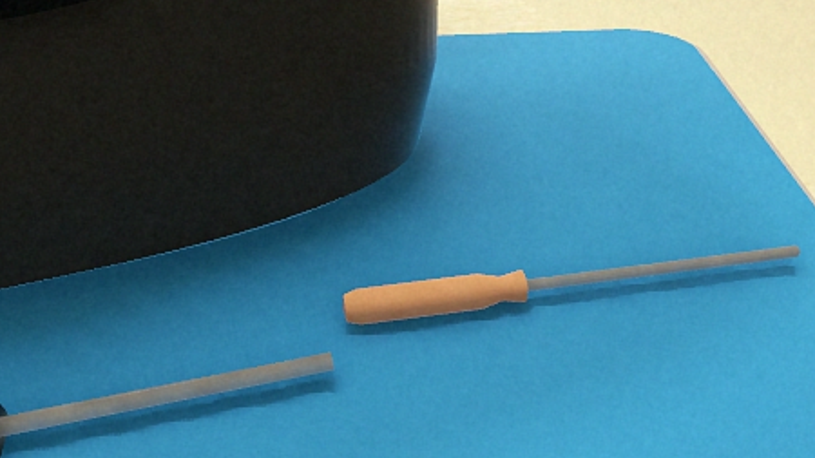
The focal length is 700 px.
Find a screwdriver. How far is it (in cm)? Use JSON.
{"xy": [435, 301], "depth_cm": 24.7}
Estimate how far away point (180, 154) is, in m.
0.251
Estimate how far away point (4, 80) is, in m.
0.218
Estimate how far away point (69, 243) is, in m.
0.264
